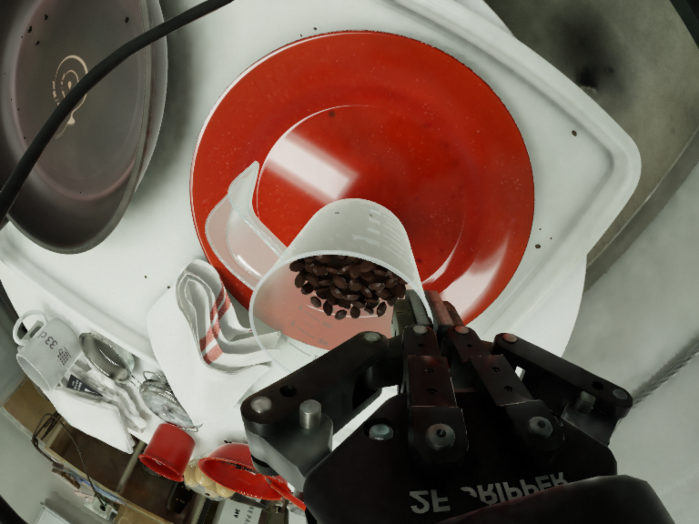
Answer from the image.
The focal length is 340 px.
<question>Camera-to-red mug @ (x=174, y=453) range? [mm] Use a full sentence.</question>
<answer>The distance from the camera to the red mug @ (x=174, y=453) is 454 mm.</answer>
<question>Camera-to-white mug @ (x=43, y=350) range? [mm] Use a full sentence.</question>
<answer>The white mug @ (x=43, y=350) appears at a camera distance of 341 mm.</answer>
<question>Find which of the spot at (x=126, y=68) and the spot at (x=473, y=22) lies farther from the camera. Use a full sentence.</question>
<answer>When the spot at (x=126, y=68) and the spot at (x=473, y=22) are compared by camera distance, the farther is the spot at (x=126, y=68).</answer>
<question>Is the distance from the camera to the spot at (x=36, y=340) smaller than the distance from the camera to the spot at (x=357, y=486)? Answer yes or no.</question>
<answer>no</answer>
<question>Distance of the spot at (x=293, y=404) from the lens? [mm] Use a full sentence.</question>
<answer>The range from the camera to the spot at (x=293, y=404) is 83 mm.</answer>
